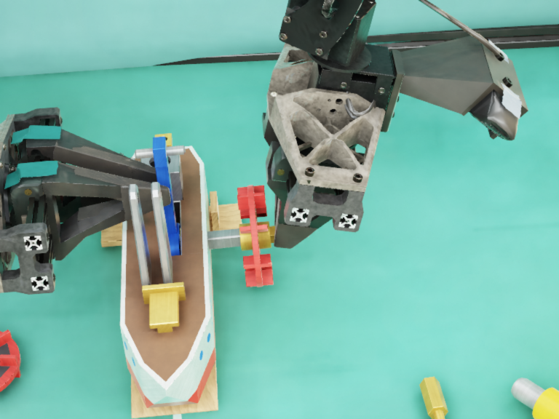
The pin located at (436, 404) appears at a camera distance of 0.926 meters.
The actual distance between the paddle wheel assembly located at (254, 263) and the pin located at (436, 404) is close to 0.152 meters.
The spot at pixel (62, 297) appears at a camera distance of 1.042 meters.
